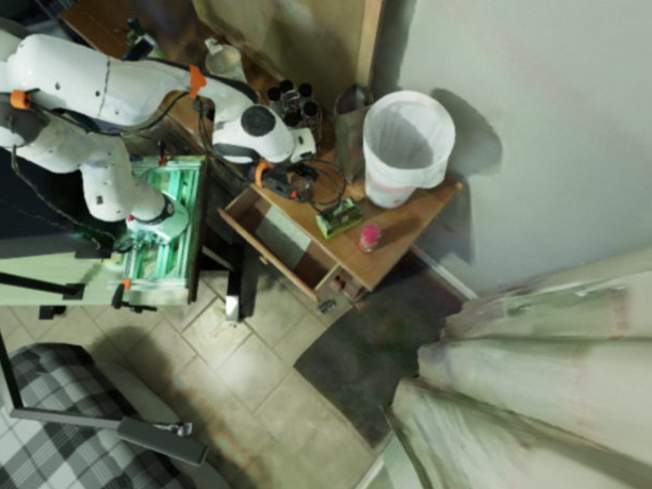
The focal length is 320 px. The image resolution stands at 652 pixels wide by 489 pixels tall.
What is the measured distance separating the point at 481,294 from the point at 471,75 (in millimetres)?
1272

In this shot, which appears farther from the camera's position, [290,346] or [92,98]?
[290,346]

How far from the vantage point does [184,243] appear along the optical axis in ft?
3.84

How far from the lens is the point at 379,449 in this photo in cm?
166.6

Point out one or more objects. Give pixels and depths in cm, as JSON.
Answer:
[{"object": "open wooden drawer", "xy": [314, 282], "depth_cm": 128.3}, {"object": "green tea box", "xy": [333, 222], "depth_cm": 95.4}, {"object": "white lined bin", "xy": [404, 119], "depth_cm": 92.5}]

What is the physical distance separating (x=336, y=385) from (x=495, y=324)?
0.97 meters

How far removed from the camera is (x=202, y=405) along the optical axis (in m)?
1.75

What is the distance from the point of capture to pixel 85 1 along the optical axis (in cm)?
143.5

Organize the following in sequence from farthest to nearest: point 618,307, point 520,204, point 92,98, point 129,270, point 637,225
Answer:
point 129,270 → point 520,204 → point 637,225 → point 618,307 → point 92,98

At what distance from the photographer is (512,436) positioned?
2.076 ft

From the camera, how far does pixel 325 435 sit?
1.69m

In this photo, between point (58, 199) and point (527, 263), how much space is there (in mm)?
1715

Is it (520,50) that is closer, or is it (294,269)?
(520,50)

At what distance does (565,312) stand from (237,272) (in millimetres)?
1513

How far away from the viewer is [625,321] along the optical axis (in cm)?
61.5

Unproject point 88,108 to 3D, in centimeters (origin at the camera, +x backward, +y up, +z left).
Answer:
(-54.4, 23.3, 40.5)

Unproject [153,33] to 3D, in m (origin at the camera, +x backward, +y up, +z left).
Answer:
(-1.370, 0.905, 0.739)

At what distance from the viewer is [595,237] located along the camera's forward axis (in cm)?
93.4
